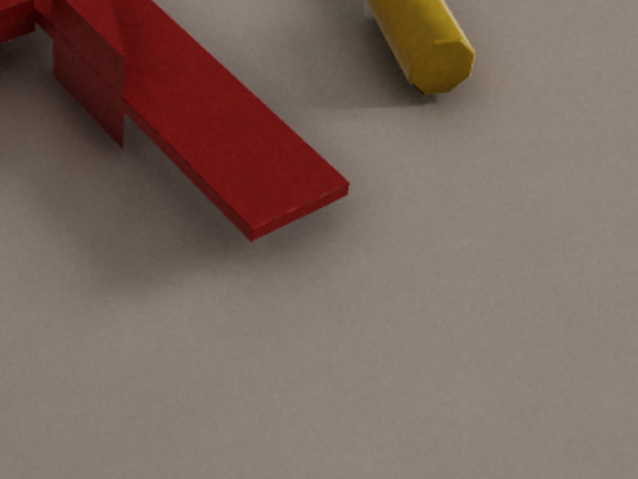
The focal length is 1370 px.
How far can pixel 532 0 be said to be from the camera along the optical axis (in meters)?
0.37

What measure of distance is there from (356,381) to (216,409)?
0.03 m

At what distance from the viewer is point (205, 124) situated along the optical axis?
0.30m

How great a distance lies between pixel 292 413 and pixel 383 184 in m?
0.07

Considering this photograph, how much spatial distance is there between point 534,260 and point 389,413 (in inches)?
2.20

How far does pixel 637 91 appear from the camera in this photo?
1.140 feet

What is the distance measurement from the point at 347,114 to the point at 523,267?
0.196 ft

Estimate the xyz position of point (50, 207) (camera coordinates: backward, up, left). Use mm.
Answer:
(-295, 7, 58)

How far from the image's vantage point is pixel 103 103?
30.9 centimetres

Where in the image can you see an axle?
(436, 57)

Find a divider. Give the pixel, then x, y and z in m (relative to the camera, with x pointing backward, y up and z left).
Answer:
(139,78), at (-0.305, 0.036, 0.040)

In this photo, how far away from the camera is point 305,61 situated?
34.1 cm

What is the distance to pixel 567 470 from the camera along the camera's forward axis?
26.3cm

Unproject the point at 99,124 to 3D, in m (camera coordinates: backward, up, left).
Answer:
(-0.315, 0.027, 0.051)

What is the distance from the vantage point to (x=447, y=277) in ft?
0.97

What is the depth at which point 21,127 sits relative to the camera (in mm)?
312
